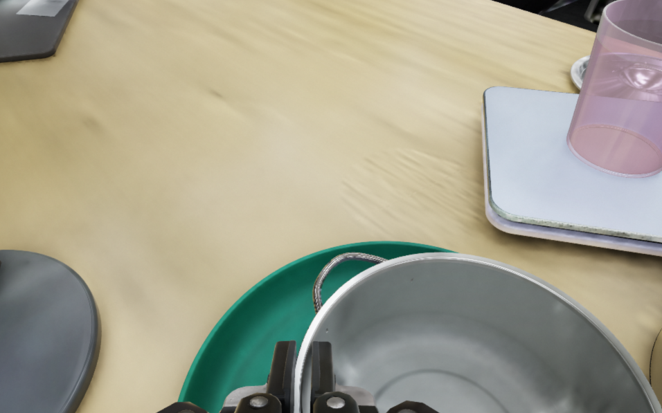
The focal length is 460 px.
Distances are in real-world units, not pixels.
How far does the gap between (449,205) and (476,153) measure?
0.063 m

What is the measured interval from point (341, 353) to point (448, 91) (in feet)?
0.916

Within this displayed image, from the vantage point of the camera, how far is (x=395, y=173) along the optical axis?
328mm

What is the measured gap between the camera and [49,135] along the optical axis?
14.16 inches

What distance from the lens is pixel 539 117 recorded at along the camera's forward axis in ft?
1.090

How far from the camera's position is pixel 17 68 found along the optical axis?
43.9 centimetres

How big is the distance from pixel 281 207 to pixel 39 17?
0.420m

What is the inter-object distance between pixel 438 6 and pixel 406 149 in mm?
296

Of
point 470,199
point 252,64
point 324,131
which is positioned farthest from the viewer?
point 252,64

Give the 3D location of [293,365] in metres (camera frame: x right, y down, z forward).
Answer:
(-0.012, 0.051, 0.149)

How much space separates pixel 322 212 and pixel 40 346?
0.552 feet

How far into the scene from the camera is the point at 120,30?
1.653 ft

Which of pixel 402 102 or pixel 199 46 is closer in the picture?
pixel 402 102

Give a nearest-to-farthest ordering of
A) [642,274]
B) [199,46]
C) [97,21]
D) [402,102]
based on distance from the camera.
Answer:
[642,274], [402,102], [199,46], [97,21]

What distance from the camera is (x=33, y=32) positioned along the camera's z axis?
1.580 ft

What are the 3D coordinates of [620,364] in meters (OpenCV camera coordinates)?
(0.102, 0.056, 0.165)

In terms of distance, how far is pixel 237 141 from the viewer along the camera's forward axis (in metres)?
0.355

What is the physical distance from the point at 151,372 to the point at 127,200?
130 mm

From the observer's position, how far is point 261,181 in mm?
320

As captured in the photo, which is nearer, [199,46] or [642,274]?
[642,274]

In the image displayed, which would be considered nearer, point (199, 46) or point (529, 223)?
point (529, 223)

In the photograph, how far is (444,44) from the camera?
480 mm

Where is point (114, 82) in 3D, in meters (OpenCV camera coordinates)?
(-0.199, -0.114, 0.420)
